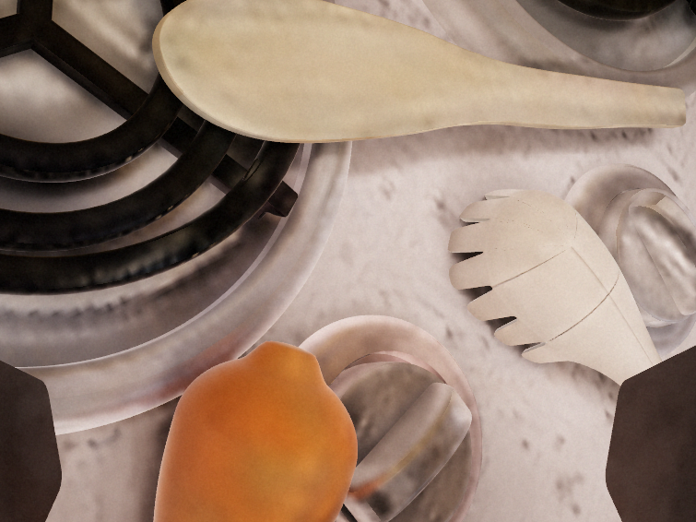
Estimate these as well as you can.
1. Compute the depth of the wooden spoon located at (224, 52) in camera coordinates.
~148 millimeters
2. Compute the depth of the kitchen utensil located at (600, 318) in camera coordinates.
~187 millimeters
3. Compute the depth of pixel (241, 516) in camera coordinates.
~129 millimeters
